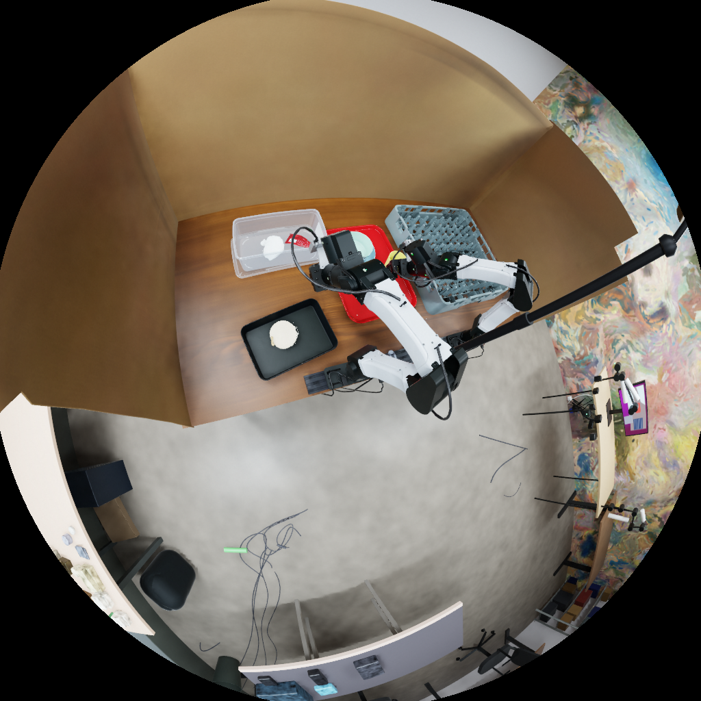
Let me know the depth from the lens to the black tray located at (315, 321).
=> 817 mm
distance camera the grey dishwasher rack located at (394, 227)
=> 969 mm
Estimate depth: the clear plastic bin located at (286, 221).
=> 810 mm
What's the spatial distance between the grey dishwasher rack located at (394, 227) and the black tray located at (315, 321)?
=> 553 mm
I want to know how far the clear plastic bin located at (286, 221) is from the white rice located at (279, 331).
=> 419 mm
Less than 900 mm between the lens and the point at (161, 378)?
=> Yes
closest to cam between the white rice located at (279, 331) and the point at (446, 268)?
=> The point at (446, 268)
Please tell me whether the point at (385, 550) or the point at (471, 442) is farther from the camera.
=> The point at (471, 442)
